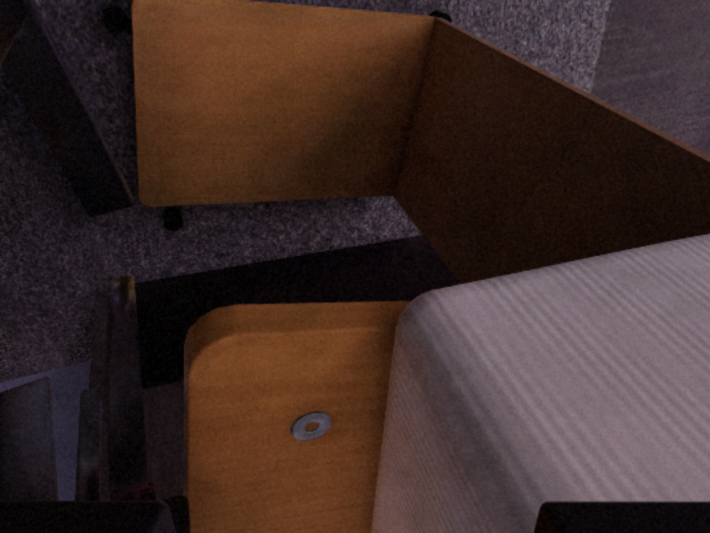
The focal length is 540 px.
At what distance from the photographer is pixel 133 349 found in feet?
1.034

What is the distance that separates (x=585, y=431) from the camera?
0.170 metres

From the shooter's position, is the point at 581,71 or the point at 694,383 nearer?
the point at 694,383

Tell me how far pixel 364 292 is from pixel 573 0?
2.014ft

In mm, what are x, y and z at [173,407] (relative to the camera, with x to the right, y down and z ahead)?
(-253, 196, 749)

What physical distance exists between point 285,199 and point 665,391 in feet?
2.576

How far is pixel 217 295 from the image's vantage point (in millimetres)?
937

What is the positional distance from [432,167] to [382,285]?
233 mm

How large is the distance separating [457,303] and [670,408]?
0.265 ft

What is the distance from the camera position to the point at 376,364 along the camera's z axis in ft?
0.820

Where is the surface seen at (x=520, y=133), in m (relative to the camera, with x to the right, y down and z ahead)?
(0.205, -0.164, 0.670)

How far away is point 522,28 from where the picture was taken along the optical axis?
36.28 inches

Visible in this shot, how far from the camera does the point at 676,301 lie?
0.225 meters

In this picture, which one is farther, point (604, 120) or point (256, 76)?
point (256, 76)

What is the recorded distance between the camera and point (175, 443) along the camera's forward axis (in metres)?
0.703

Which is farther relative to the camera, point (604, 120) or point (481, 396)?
point (604, 120)

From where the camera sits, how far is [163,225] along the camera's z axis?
91.4 cm
